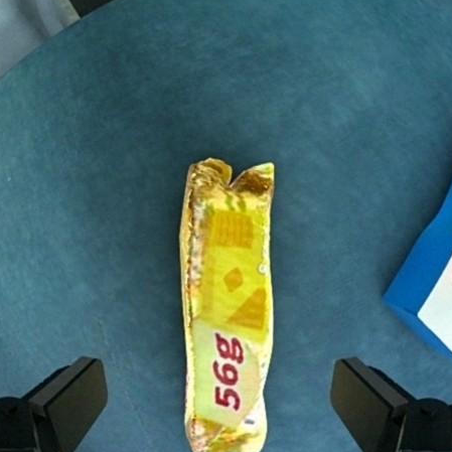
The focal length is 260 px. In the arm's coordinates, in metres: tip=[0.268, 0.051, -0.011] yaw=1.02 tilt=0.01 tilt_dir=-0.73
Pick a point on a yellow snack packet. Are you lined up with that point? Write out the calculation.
Yellow snack packet: pixel (237, 253)
Spot straight below the gripper: (219, 344)
Error right in the picture ≈ 0.008 m
Error up in the picture ≈ 0.047 m
Picture right, in the arm's axes = (cos(yaw), sin(yaw)) = (cos(1.02), sin(1.02)) = (0.523, 0.852)
Picture up, in the arm's axes = (-sin(yaw), cos(yaw)) = (-0.852, 0.523)
Move = error right × picture right + error up × picture up = 0.008 × (0.523, 0.852) + 0.047 × (-0.852, 0.523) = (-0.036, 0.031) m
Goal = tip + move = (0.268, 0.051) + (-0.036, 0.031) = (0.232, 0.082) m
Length of the move = √((-0.036)² + 0.031²) = 0.048 m
Lined up (within 0.02 m)? 0.048 ≥ 0.02, so no
